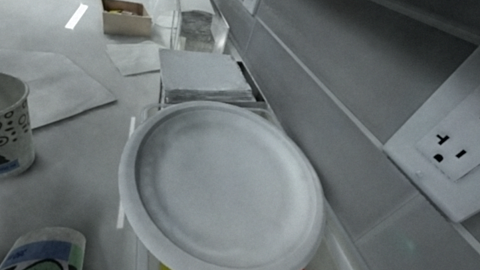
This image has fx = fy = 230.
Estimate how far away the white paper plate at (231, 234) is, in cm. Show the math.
Real size: about 20.7 cm
Edges: (124, 147), (319, 245)
Size in pixels = sqrt((319 - 124)^2 + (245 - 147)^2) = 218 px
Distance from the camera = focal length * real size / size in pixels = 230 * 20.7 / 218 = 21.8 cm
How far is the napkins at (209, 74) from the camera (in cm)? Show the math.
Real size: about 14.1 cm
Edges: (161, 72), (243, 76)
Size in pixels = sqrt((243 - 161)^2 + (76 - 72)^2) = 82 px
Distance from the camera = focal length * real size / size in pixels = 230 * 14.1 / 82 = 39.5 cm
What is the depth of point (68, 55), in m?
0.529
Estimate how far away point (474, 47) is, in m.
0.155
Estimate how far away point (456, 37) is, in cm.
16.4
